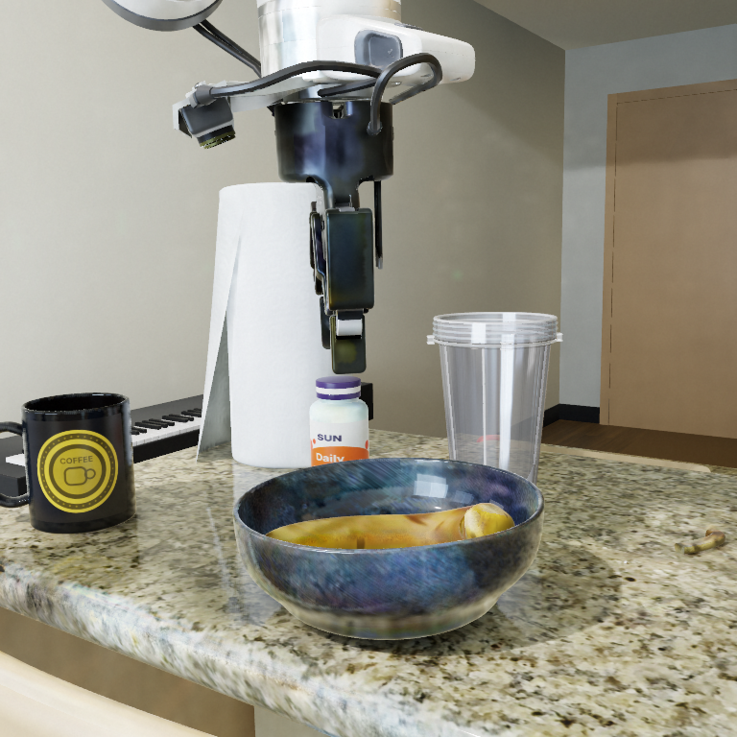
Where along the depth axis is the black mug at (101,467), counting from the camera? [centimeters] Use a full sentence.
The camera sees the black mug at (101,467) at a depth of 62.4 cm.
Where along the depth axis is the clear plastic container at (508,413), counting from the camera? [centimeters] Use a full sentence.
The camera sees the clear plastic container at (508,413) at a depth of 61.5 cm.
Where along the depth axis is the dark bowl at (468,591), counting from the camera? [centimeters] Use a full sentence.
The camera sees the dark bowl at (468,591) at a depth of 41.4 cm.
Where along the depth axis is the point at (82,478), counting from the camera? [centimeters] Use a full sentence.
The camera sees the point at (82,478) at a depth of 61.7 cm.
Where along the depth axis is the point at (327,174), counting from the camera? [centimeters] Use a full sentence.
The camera sees the point at (327,174) at a depth of 48.2 cm.
